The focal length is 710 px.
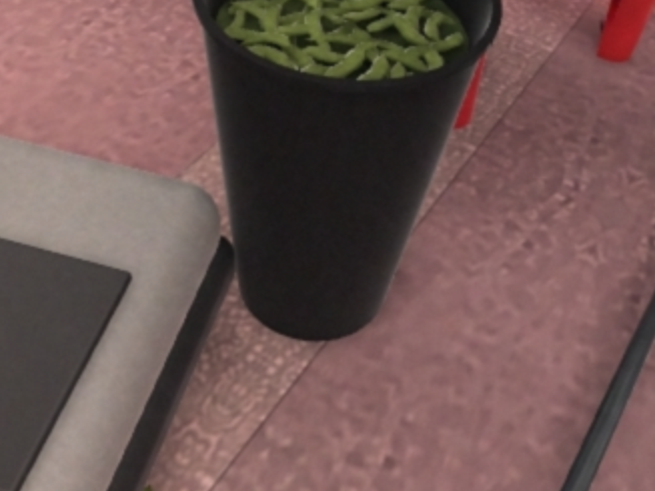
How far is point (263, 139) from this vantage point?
0.557 metres

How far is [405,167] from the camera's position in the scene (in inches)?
22.88

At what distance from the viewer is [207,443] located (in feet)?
2.306

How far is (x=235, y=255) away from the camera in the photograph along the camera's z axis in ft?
2.506

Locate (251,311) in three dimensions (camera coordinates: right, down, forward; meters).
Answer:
(-0.091, 0.079, 0.805)

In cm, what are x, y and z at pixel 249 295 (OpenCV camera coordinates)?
(-9.0, 5.8, 77.9)

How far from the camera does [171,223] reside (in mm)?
624

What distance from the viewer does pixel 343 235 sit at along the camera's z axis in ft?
2.071

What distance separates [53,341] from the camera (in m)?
0.528

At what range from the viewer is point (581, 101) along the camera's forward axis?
1112 mm
